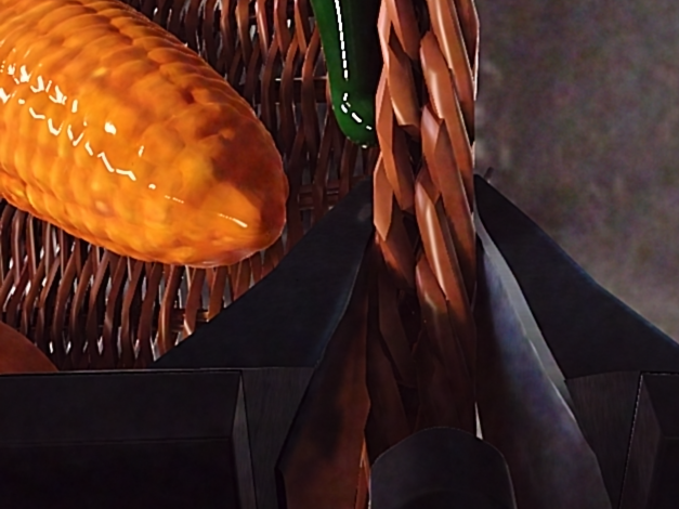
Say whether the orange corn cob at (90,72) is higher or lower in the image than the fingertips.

higher

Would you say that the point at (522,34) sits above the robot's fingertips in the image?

yes

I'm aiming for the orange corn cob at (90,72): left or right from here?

left

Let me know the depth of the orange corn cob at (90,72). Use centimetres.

15.1

